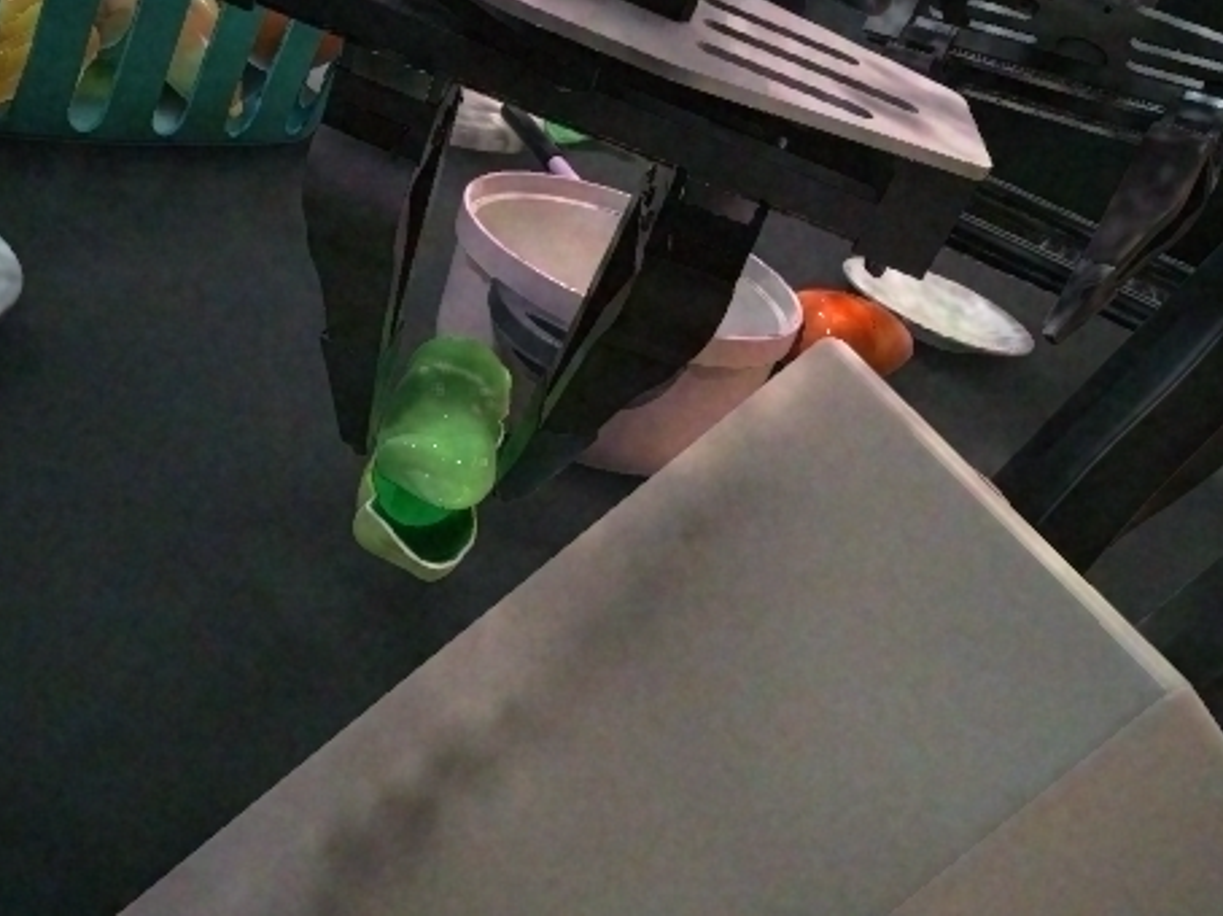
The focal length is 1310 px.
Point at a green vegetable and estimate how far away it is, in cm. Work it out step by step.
Location: (459, 397)
Opposite edges: (377, 434), (495, 476)
Apparent size = sqrt((495 - 377)^2 + (476 - 434)^2) = 125 px
Real size: about 2.6 cm
Distance = focal length * real size / apparent size = 1310 * 2.6 / 125 = 27.2 cm
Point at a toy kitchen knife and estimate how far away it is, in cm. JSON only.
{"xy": [1089, 472], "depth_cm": 15.1}
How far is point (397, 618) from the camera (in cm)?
30.9
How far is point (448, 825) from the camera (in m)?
0.160
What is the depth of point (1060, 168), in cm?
101.8
